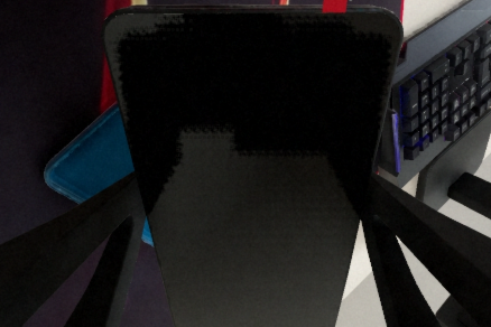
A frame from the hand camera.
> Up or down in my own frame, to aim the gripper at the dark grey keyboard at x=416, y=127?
Down
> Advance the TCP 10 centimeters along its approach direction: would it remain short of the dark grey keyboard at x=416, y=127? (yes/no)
Yes
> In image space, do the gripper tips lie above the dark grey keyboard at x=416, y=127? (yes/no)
No
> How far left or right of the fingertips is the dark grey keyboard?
Right: 17.2 centimeters
